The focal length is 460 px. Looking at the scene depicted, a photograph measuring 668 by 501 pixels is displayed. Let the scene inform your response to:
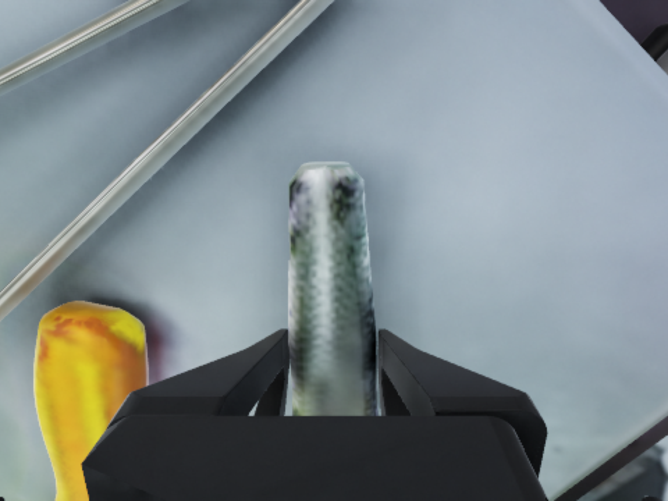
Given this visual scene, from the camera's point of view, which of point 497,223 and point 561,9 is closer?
point 561,9

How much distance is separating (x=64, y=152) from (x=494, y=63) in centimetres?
14.6

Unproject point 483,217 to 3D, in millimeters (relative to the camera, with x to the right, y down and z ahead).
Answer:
(54, -12, 167)

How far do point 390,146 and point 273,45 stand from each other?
0.170ft

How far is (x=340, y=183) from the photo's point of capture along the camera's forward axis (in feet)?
0.409

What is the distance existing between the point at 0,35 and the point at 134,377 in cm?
12.2

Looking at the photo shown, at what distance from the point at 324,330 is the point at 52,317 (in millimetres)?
100

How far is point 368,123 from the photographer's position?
0.506ft

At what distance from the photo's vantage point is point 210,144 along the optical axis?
15.8cm

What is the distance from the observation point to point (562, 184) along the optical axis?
16.2 centimetres

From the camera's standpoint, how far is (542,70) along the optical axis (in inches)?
5.77

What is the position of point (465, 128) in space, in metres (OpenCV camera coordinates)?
(0.044, -0.041, 0.154)

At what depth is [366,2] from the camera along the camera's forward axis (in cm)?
14.0

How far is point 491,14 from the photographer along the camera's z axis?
0.461 feet

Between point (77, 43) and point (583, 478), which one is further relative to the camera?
point (583, 478)

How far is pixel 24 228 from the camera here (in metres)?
0.171

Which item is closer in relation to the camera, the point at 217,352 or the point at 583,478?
the point at 217,352
